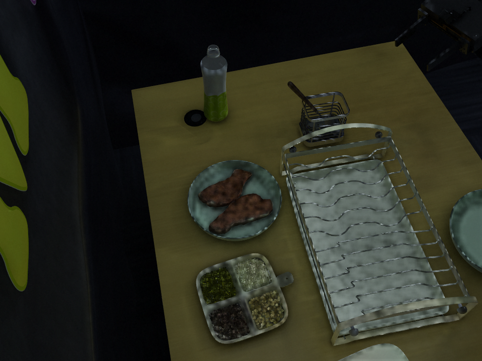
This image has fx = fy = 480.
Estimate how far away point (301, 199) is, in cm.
108.3
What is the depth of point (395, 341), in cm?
90.0
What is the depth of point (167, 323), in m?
0.932
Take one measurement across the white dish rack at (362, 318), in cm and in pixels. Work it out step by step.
True size ≈ 26.2 cm
Edges: (309, 249), (428, 213)
Size in pixels = √((428 - 309)² + (249 - 213)²) = 124 px
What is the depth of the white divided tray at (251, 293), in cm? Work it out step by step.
True size ≈ 18.6 cm
Edges: (203, 310), (293, 280)
Size in pixels = √((293 - 203)² + (310 - 280)²) = 95 px
Depth = focal length · true size / size in pixels = 480 · 18.6 / 95 = 94.0 cm
